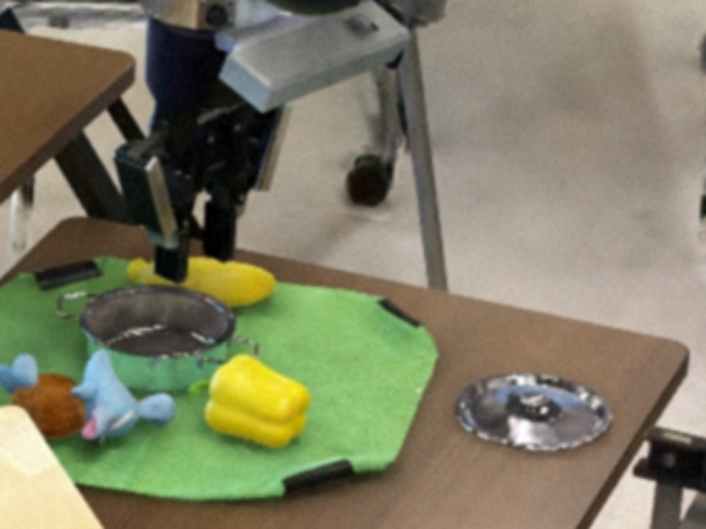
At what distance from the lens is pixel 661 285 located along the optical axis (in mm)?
4126

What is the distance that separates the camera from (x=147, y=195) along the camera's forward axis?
2286mm

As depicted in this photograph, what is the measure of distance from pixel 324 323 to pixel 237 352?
7.2 centimetres

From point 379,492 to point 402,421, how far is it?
8.6cm

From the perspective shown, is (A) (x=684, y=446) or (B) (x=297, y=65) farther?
(B) (x=297, y=65)

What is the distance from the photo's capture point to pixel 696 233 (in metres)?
4.253

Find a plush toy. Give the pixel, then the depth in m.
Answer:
(107, 402), 2.256 m

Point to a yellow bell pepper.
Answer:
(247, 400)

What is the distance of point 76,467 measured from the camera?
7.367 feet

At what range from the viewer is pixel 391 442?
7.532ft

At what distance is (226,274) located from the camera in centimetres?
242.9

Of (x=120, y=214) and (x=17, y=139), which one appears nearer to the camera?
(x=17, y=139)

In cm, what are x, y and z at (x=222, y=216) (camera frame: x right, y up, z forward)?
(-8.3, 3.1, 236.7)

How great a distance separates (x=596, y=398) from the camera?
235.9 cm

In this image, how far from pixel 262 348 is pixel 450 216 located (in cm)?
187.4

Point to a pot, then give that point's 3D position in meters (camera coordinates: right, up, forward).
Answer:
[168,327], at (-0.120, -0.041, 2.408)

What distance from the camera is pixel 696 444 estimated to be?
207.0cm

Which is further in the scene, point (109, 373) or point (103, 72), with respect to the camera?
point (103, 72)

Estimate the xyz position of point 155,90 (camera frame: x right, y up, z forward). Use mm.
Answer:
(-122, 107, 2290)

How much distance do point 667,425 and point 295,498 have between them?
1.635 meters
